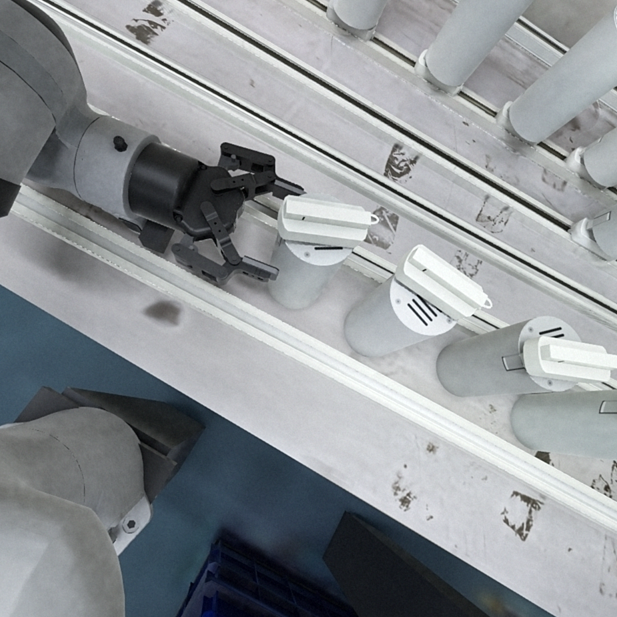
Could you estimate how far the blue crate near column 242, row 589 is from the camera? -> about 78.1 cm
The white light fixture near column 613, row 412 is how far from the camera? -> about 40.0 cm
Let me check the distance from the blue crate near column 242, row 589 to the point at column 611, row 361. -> about 78.3 cm
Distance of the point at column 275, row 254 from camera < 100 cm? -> yes
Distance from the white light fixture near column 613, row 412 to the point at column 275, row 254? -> about 38.0 cm
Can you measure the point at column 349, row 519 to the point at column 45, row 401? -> about 89.7 cm
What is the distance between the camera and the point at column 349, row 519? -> about 107.0 cm
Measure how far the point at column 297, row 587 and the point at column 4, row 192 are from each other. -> about 104.5 cm
